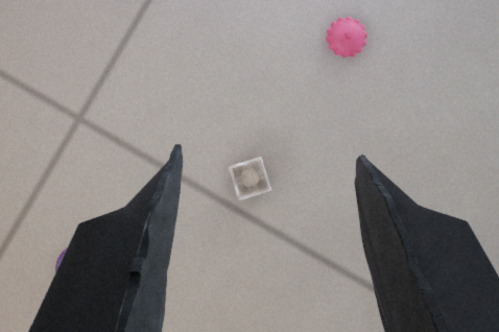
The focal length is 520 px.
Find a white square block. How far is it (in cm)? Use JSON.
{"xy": [247, 181], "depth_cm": 32.2}
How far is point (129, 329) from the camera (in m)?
0.070
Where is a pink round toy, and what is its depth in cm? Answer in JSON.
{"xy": [350, 39], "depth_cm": 32.8}
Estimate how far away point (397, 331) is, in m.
0.081
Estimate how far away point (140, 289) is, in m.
0.076
